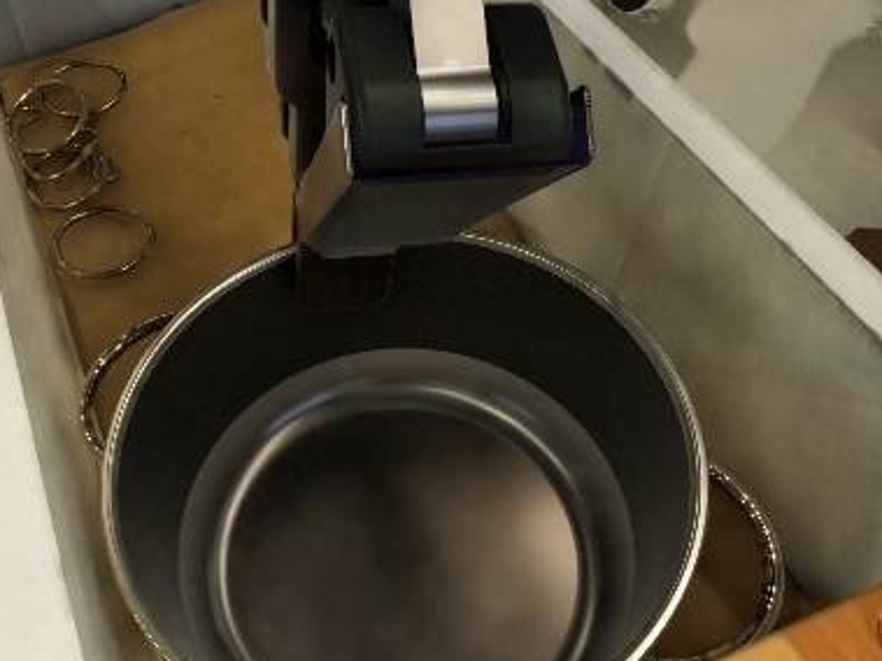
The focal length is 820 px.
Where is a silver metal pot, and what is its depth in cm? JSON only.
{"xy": [289, 576], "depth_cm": 21.1}
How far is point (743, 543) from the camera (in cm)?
20.0
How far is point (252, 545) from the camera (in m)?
0.217
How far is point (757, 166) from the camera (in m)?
0.180
